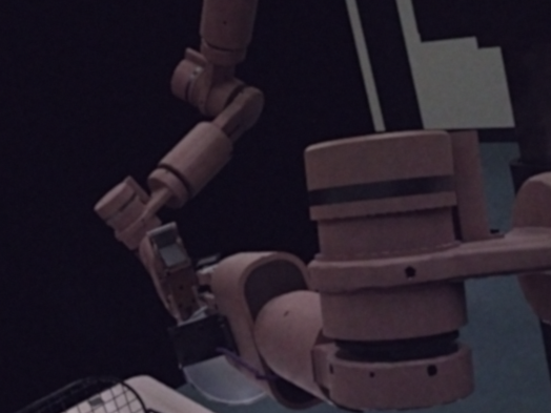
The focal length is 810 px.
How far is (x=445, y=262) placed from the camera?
292 millimetres

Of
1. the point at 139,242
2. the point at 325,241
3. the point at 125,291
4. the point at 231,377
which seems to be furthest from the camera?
the point at 125,291

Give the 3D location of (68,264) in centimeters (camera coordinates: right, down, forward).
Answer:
(-50.4, 14.1, 194.3)

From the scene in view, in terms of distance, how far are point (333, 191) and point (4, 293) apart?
169.9cm

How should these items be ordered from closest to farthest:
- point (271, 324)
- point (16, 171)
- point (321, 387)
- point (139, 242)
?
point (321, 387)
point (271, 324)
point (139, 242)
point (16, 171)

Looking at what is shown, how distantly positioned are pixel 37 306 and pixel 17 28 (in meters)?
0.650

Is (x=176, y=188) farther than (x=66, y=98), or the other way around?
(x=66, y=98)

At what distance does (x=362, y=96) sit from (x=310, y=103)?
20.5cm

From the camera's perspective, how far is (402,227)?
293 mm

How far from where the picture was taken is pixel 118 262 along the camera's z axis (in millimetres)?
2023

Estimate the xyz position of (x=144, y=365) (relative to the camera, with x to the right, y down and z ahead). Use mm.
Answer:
(-341, 414, 2077)

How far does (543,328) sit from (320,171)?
2.078ft

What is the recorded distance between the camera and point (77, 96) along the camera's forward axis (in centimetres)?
194.3

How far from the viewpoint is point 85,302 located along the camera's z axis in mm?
1973

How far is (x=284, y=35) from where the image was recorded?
231.0 centimetres

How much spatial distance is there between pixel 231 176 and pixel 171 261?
4.724 feet

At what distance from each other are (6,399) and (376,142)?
177.6 centimetres

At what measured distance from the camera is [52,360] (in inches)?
75.88

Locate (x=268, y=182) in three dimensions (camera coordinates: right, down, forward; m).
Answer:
(-0.020, -0.068, 2.297)

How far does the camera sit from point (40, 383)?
1913 millimetres

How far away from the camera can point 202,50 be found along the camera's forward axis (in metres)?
1.167

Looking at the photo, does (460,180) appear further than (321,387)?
No

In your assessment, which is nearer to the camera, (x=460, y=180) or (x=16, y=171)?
(x=460, y=180)
